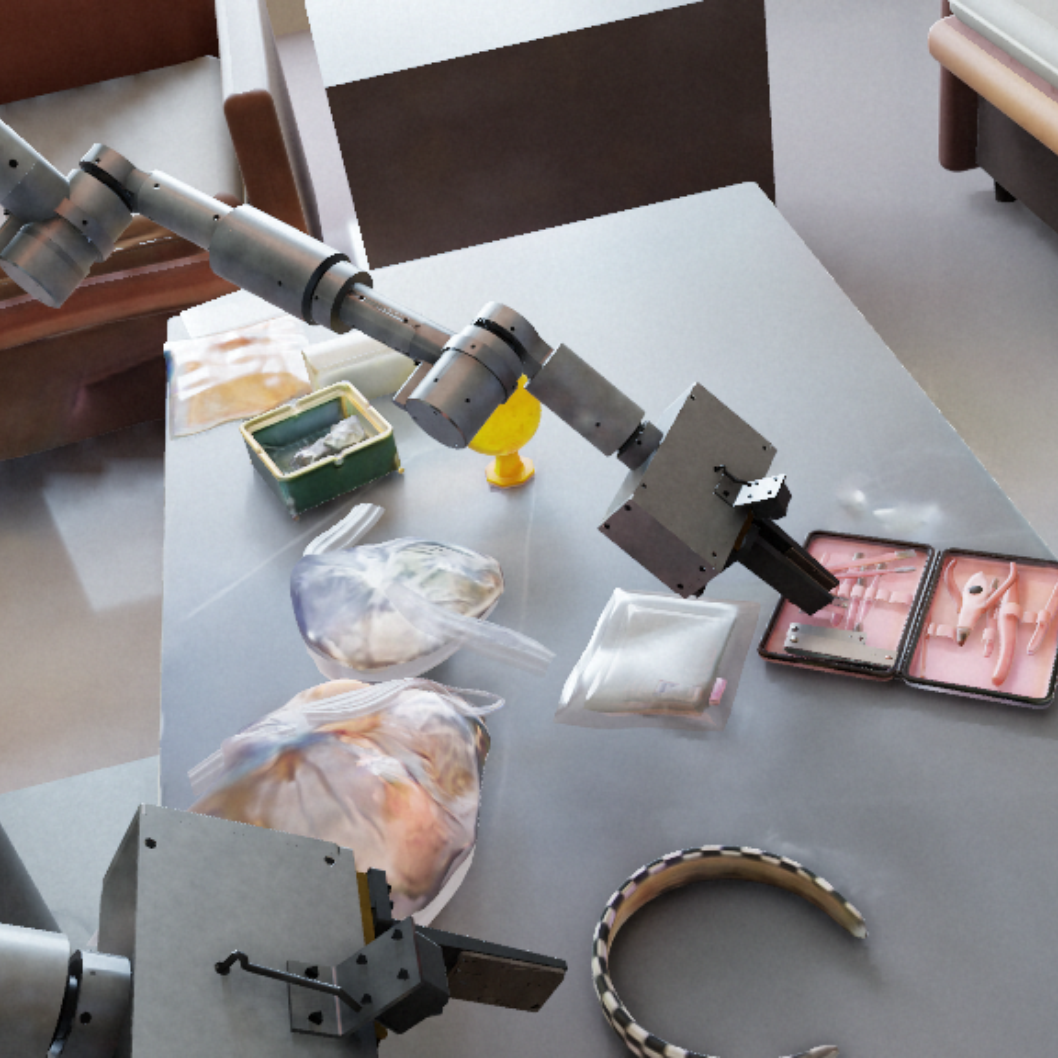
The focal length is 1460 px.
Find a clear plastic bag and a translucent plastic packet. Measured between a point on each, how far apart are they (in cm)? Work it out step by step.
Clear plastic bag: pixel (362, 597), depth ≈ 111.1 cm
Translucent plastic packet: pixel (645, 673), depth ≈ 107.2 cm
Difference across the image ≈ 21.8 cm
Depth difference = 111.1 - 107.2 = 3.9 cm
Distance = sqrt(difference across the image^2 + depth difference^2) = sqrt(21.8^2 + 3.9^2) = 22.1 cm
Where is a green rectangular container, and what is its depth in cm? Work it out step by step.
Pixel: (364, 465)
Opposite edges: (260, 475), (385, 420)
Apparent span = sqrt((385 - 260)^2 + (475 - 420)^2) = 137 px
Real span ≈ 12.6 cm
Depth = focal length * real span / apparent span = 1460 * 12.6 / 137 = 134.3 cm
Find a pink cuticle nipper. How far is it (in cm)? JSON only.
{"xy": [968, 618], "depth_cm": 106.1}
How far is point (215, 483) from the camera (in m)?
1.39
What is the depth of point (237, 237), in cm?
109.1
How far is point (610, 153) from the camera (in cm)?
214.5
